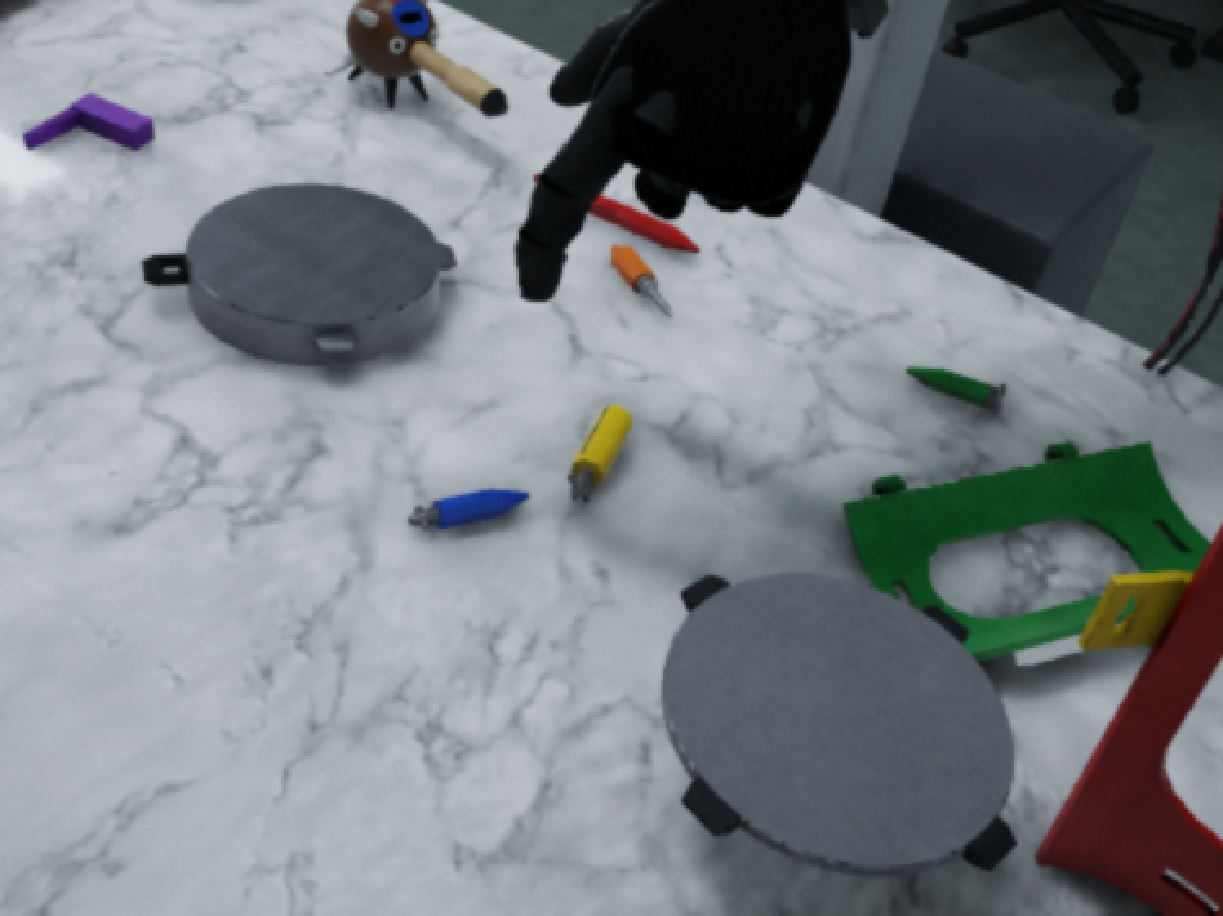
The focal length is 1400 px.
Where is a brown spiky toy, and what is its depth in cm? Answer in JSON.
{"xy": [380, 29], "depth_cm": 89.4}
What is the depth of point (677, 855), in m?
0.511
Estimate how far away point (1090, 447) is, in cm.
74.8
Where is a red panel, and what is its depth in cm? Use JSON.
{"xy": [1100, 829], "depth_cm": 51.5}
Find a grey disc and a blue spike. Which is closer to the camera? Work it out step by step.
Grey disc: at (305, 243), depth ≈ 73.8 cm
Blue spike: at (488, 509), depth ≈ 62.6 cm
Depths: 62.6 < 73.8
Closer: blue spike
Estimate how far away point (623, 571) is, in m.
0.622
